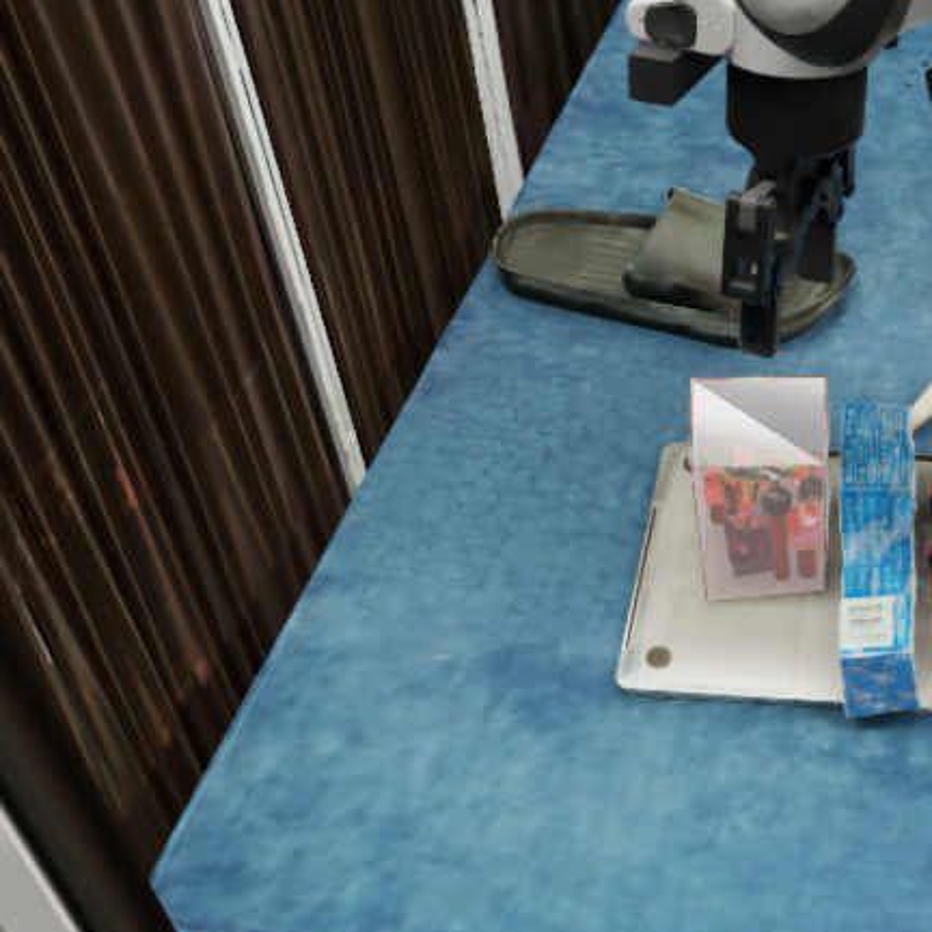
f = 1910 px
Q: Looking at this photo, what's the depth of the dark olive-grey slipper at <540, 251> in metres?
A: 1.44 m
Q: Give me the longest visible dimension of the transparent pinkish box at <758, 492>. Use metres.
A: 0.14 m
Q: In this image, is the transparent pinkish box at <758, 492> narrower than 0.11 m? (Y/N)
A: Y
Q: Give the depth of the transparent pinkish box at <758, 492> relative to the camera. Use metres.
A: 1.13 m
